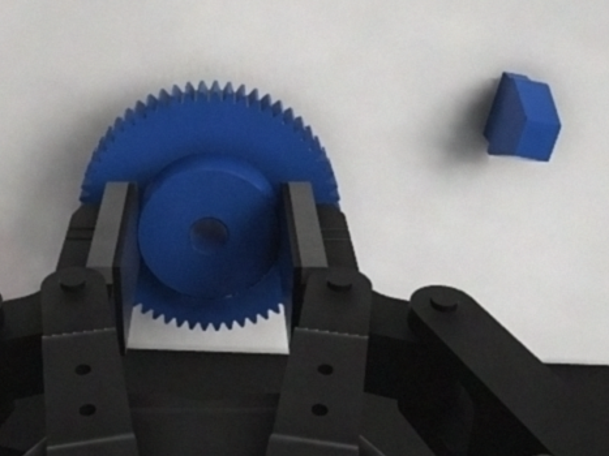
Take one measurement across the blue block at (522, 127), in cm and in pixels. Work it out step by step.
Physical size ≈ 2.1 cm
Endpoints: (512, 158), (537, 82)
Size in pixels = √((537 − 512)² + (158 − 82)²) = 80 px
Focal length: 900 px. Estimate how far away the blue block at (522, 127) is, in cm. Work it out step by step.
Depth = focal length × physical size / size in pixels = 900 × 2.1 / 80 = 23.6 cm
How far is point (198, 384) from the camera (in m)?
0.284
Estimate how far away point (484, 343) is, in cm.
15.2
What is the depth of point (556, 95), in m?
0.242
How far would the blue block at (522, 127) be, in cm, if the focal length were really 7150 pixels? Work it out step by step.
Depth = focal length × physical size / size in pixels = 7150 × 2.1 / 80 = 187.7 cm
